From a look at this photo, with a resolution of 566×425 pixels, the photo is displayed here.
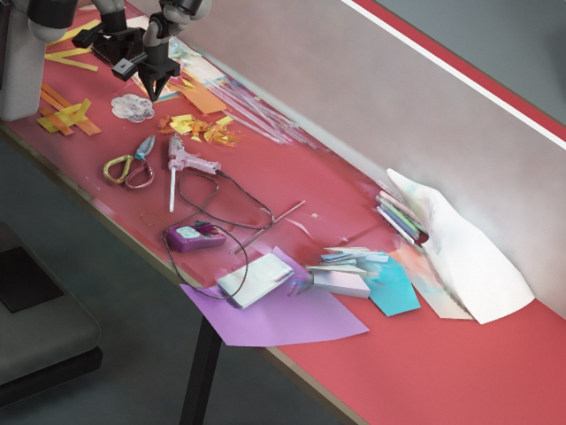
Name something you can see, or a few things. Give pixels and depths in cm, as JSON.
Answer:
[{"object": "teal sheet", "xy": [388, 282], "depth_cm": 340.3}, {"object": "purple block", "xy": [209, 234], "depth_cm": 338.1}, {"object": "purple sheet", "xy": [263, 324], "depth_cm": 324.4}, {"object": "pale sheet", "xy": [438, 298], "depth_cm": 340.7}]

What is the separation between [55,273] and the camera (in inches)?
171.20

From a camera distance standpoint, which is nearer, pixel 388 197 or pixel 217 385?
pixel 388 197

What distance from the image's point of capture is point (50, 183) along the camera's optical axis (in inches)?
182.67

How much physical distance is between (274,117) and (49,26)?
2.306 feet

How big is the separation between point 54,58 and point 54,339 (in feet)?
2.162

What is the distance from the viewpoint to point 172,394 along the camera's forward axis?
13.388ft

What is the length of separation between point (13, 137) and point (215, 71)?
0.575 m

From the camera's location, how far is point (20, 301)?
3938 millimetres

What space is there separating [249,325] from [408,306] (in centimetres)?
34.4

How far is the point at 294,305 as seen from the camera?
3.303m

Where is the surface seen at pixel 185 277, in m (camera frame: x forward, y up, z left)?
(3.310, -0.131, 0.197)

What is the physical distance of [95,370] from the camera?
13.172ft

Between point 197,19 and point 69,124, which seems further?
point 69,124

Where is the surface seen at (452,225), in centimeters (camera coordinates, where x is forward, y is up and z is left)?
(348.2, -2.7, -35.9)

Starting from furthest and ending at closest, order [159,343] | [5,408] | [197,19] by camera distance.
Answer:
[159,343] > [5,408] > [197,19]

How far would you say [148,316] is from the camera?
4.286 m

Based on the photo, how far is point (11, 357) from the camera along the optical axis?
3.805 meters
